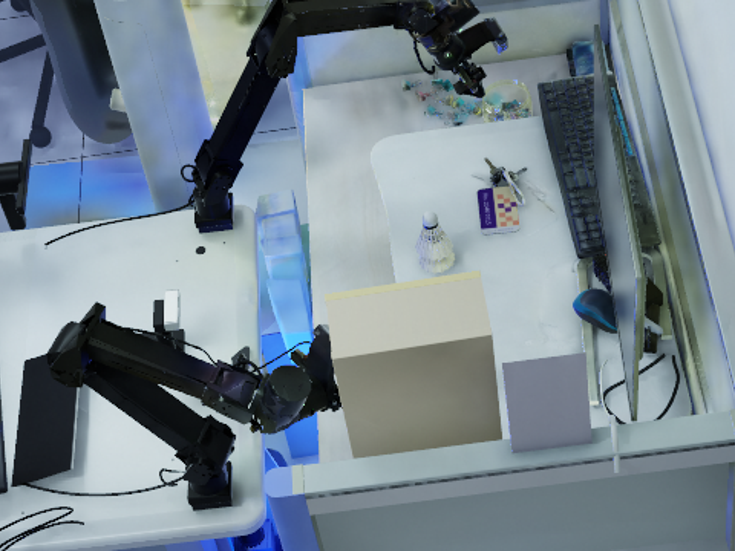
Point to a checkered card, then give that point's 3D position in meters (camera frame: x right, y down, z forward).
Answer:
[498,205], at (0.226, -0.120, 2.976)

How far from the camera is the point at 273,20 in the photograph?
2895 millimetres

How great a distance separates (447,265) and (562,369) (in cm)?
82.9

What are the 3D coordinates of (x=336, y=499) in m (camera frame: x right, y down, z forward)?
(-0.040, 0.285, 2.193)

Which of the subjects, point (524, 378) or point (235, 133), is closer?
point (524, 378)

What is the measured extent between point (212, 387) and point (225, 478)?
275 millimetres

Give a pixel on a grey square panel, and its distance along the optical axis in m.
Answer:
(556, 407), 2.126 m

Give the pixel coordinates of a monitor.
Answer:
(628, 251)

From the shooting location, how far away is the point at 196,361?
2462 mm

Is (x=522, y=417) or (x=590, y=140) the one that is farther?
(x=590, y=140)

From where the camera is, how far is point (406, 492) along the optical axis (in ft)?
7.184

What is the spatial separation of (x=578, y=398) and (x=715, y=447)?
195mm

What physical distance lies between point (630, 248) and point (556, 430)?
33.2cm

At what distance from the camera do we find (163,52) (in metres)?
3.123

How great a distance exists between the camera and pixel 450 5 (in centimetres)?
294.0

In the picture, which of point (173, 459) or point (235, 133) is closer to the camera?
point (173, 459)

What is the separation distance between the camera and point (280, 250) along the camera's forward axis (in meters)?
3.388

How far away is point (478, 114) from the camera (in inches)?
126.96

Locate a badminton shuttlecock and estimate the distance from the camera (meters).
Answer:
(427, 250), 2.866 meters

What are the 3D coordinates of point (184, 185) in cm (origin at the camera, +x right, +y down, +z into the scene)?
(-35.6, -17.4, 336.6)

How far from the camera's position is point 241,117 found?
2927 millimetres
